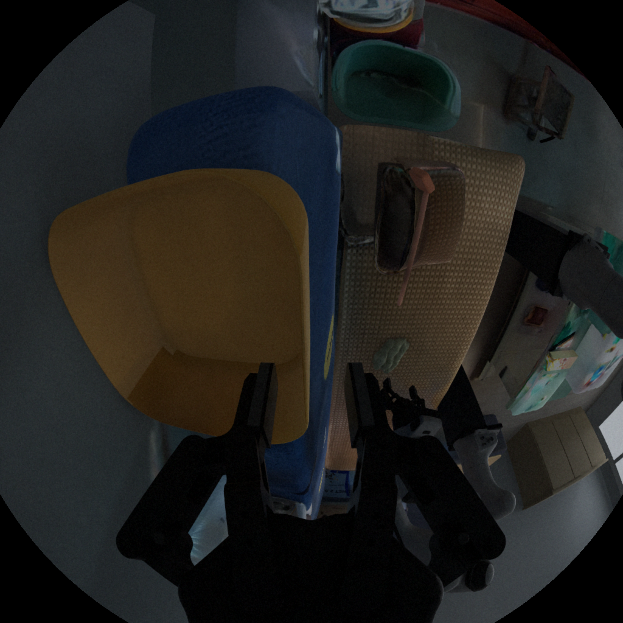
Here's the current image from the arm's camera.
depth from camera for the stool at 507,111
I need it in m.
0.524
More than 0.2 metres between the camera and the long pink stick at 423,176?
Yes
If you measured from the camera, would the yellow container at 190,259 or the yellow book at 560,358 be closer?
yellow container
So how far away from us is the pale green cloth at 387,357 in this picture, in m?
0.755
